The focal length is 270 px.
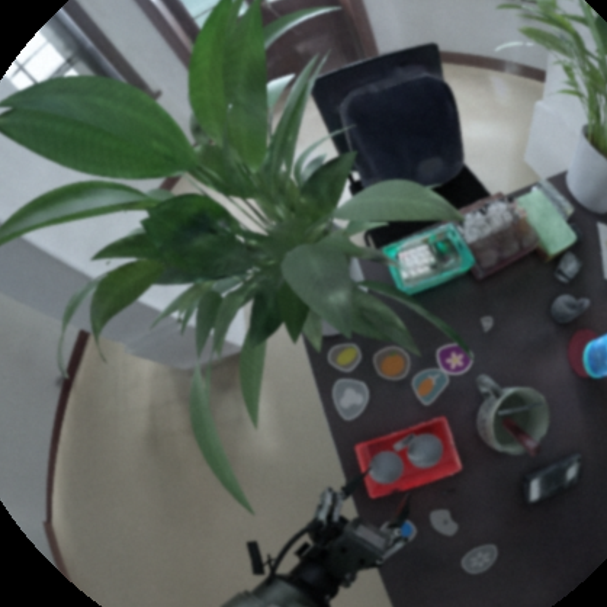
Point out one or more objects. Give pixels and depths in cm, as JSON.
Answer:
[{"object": "brown flat case", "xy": [495, 251], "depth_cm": 38.5}, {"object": "water bottle", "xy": [596, 355], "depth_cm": 22.9}, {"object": "potted plant", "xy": [143, 144], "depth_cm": 12.2}]

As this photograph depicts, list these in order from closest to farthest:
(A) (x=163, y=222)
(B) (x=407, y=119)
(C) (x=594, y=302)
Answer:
(A) (x=163, y=222) < (C) (x=594, y=302) < (B) (x=407, y=119)

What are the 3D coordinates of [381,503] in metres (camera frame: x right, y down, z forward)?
(0.124, 0.347, 0.358)

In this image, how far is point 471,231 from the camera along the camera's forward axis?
39.7 cm

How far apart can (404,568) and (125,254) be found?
0.641m

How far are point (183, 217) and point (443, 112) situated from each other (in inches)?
30.37

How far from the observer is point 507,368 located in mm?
350

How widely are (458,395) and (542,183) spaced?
509 millimetres

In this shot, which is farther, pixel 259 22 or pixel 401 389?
pixel 401 389

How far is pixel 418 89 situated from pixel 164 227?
76.1 centimetres

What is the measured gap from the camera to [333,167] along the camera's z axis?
0.878 ft

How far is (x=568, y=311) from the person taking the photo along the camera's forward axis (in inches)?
11.44

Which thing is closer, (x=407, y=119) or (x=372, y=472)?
(x=372, y=472)

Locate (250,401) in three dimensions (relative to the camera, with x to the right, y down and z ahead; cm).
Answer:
(-5.2, 9.4, 24.3)

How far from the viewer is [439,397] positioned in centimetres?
38.7

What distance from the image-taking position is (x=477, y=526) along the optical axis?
0.889 ft

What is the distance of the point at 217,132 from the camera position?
0.139 meters

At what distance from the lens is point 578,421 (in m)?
0.251
